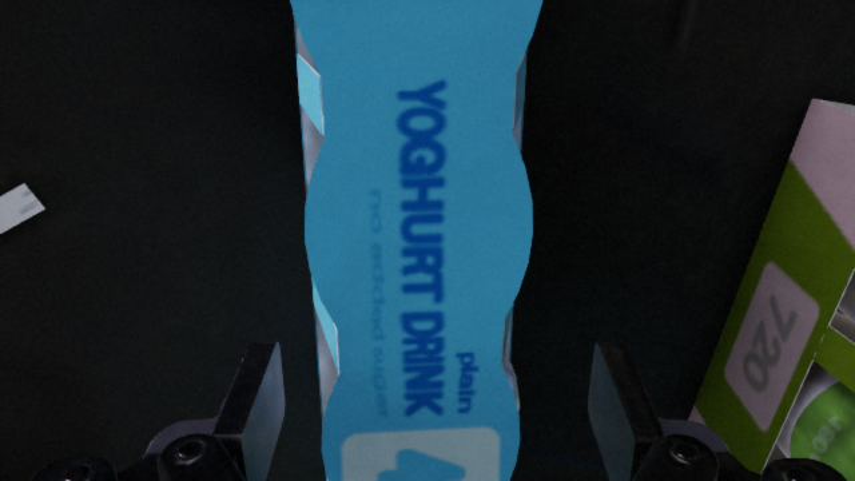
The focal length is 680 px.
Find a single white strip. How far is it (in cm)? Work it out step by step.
Location: (28, 206)
Edge pixels: (6, 192), (23, 221)
Size in pixels = √((23 - 6)² + (221 - 192)²) = 34 px
True size ≈ 1.3 cm
Distance = focal length · true size / size in pixels = 680 · 1.3 / 34 = 26.0 cm
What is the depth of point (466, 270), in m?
0.170
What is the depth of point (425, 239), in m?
0.166
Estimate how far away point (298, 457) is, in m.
0.319
